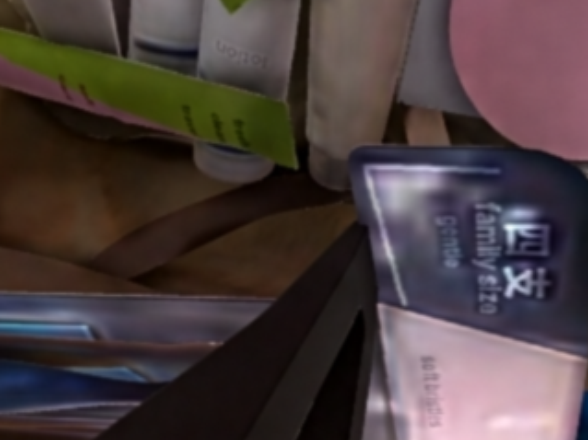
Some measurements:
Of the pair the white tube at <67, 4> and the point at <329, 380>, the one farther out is the white tube at <67, 4>.
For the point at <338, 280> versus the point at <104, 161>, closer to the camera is the point at <338, 280>.
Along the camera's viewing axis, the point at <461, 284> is 112 millimetres out.
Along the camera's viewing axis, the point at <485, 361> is 125 millimetres out.
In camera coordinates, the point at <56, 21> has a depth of 209 millimetres.
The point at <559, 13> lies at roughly 161 millimetres from the camera.
